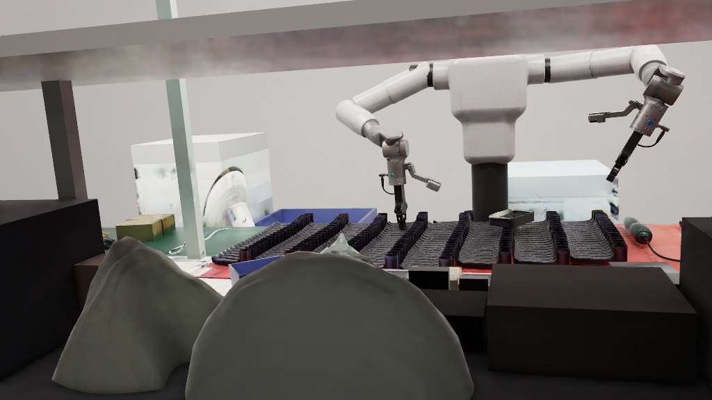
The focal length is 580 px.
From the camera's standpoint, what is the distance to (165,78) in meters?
1.41

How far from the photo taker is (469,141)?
202.7cm

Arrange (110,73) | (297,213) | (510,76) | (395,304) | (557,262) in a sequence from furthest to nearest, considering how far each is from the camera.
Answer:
(297,213)
(510,76)
(557,262)
(110,73)
(395,304)

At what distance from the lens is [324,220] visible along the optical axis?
333.5 centimetres

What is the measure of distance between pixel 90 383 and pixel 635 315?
2.891 ft

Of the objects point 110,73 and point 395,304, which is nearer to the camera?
point 395,304

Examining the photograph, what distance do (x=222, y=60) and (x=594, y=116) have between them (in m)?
1.06

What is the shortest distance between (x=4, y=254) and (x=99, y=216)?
0.26m

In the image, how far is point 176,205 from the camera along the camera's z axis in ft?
9.27

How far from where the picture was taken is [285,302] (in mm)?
860

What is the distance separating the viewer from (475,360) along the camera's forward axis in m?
1.00

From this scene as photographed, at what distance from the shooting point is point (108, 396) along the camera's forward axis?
95.0 centimetres

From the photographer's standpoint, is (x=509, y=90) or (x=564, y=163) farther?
(x=564, y=163)

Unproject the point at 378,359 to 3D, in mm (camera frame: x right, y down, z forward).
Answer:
(32, 225, 816)

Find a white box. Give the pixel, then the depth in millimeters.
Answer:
(223, 143), 2769 millimeters

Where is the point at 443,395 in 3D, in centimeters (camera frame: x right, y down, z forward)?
(12.5, 28.0, 82.8)

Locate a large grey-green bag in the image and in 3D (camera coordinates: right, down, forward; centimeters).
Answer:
[147,296], at (-37.6, 17.3, 103.9)

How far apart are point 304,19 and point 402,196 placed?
1281 millimetres

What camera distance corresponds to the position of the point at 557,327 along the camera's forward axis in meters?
0.91
